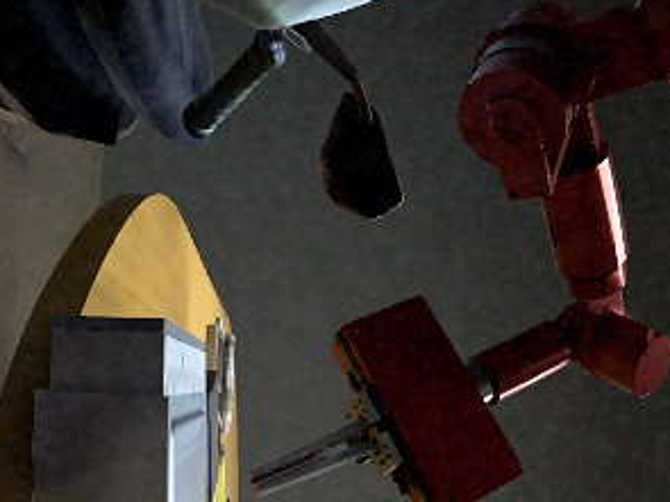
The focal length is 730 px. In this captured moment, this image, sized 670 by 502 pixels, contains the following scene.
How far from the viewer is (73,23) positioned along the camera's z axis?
1.089 meters

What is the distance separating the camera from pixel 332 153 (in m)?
0.683

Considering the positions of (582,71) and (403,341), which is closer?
(582,71)

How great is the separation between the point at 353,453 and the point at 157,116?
0.595 m

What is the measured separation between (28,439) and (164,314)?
0.944 feet

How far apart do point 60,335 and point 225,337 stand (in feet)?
2.612

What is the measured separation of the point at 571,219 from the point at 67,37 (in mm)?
890

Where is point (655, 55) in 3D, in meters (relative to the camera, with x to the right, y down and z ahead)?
(0.188, -0.110, 0.390)

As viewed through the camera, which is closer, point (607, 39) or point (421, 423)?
point (607, 39)

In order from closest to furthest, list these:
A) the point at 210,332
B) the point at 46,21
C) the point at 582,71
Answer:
the point at 582,71, the point at 210,332, the point at 46,21

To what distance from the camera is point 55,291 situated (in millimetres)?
303

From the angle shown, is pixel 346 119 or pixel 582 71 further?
pixel 346 119

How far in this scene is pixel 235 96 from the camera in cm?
67.2

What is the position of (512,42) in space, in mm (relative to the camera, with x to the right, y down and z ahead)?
(103, -118, 401)

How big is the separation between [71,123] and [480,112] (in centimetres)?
94.2

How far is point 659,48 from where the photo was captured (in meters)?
0.366

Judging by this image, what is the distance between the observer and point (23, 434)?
9.38 inches

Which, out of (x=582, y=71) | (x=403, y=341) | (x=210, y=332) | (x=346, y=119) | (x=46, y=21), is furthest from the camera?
(x=46, y=21)

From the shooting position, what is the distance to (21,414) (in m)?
0.245

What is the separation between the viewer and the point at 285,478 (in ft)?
1.606

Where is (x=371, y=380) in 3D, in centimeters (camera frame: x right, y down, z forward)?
(2.7, 9.5, 53.4)

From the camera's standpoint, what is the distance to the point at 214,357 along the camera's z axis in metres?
0.835

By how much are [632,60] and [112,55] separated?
662 millimetres
